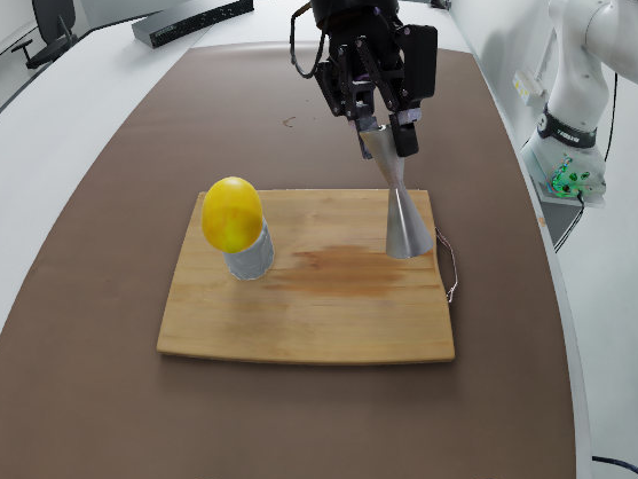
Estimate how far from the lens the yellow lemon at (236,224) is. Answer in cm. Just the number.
32.2

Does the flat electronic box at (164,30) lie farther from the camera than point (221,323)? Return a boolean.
True

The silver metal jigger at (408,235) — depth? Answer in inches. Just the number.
12.1

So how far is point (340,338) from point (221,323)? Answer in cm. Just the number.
13.3

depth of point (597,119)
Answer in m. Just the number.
0.479

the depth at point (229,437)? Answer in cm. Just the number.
31.2

